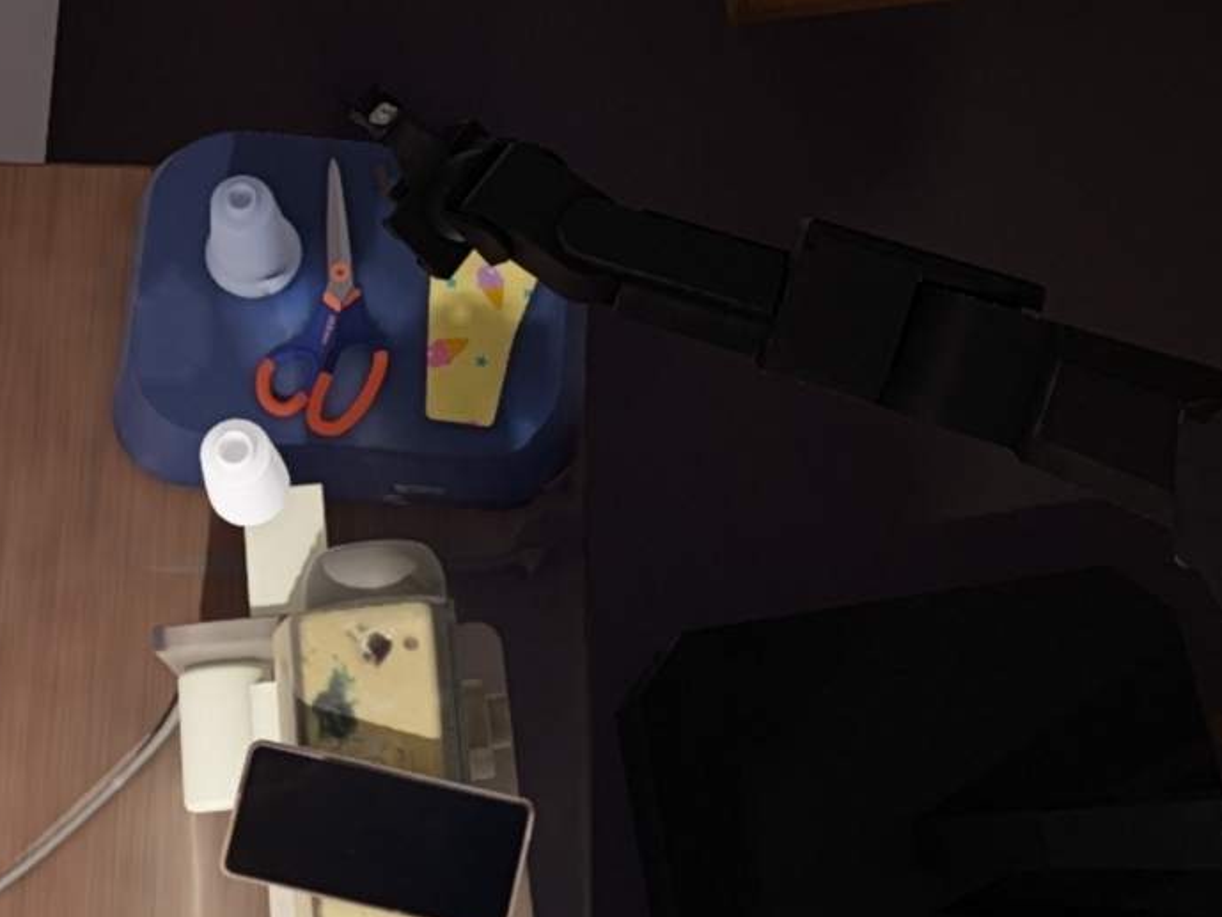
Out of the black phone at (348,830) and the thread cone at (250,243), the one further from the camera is the thread cone.
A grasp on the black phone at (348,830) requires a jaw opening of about 8 centimetres.
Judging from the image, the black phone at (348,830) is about 17 centimetres long.
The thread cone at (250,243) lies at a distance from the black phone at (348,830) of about 44 centimetres.
